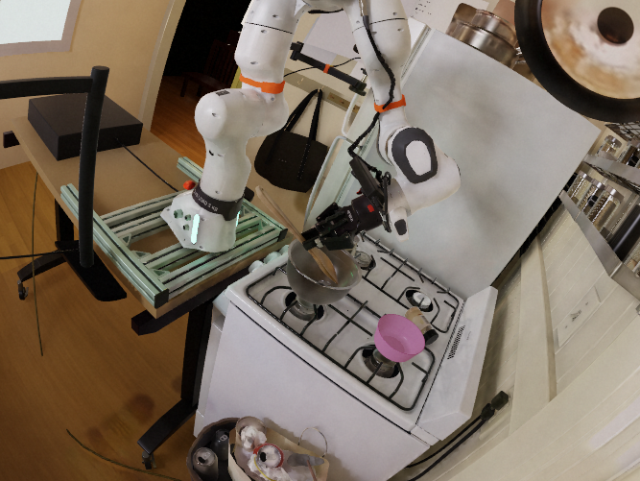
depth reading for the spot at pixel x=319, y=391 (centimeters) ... 73.5
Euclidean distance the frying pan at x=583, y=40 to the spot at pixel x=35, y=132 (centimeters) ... 163.2
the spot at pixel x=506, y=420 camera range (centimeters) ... 54.2
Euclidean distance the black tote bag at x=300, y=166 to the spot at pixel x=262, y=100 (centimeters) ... 155.8
